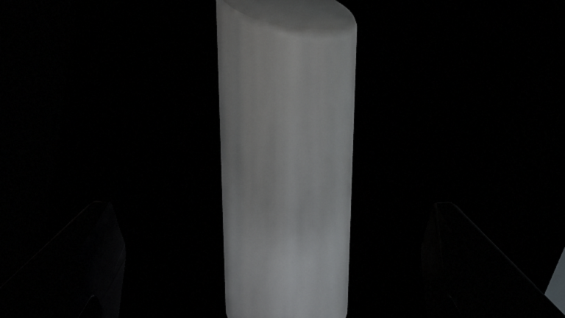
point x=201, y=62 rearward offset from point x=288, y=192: 2.5 centimeters
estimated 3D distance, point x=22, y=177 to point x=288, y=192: 6.8 centimeters
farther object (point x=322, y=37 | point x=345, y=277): point x=345, y=277
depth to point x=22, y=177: 13.7 centimeters
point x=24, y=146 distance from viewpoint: 13.3 centimeters
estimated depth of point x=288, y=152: 12.4 centimeters
